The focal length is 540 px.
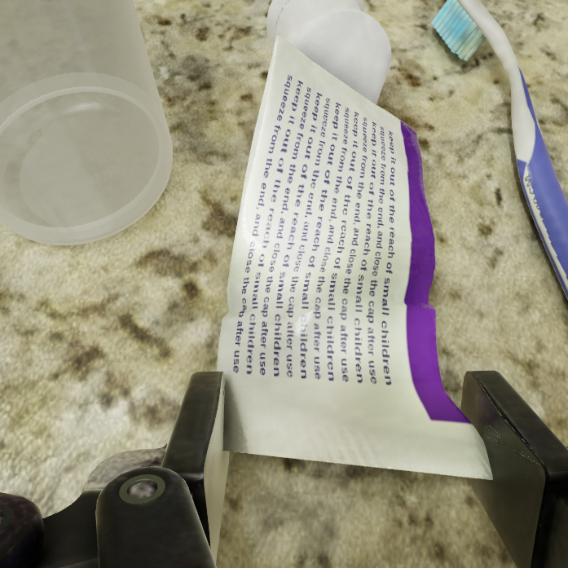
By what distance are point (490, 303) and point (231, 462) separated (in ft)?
0.287

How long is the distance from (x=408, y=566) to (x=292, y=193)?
0.310ft

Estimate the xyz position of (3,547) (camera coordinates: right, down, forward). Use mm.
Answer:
(-33, 31, 63)

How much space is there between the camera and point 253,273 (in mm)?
131

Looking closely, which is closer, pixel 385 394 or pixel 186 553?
pixel 186 553

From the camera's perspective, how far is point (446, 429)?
105 millimetres

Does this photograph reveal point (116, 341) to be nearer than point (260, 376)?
No

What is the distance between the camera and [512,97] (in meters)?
0.177

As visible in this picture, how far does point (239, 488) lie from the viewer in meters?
0.137

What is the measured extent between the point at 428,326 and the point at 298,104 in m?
0.062

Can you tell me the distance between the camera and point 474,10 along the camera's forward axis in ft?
0.617

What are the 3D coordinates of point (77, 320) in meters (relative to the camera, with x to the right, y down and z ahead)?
(-0.059, 0.011, 0.156)

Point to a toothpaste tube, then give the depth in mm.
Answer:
(337, 295), 123 mm

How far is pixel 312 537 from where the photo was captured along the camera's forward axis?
13.2 cm

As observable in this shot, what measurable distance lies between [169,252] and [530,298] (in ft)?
0.358

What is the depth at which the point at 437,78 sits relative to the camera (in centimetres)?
20.0

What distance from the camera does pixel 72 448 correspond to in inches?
5.54

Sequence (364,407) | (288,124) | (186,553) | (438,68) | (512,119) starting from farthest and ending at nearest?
1. (438,68)
2. (512,119)
3. (288,124)
4. (364,407)
5. (186,553)
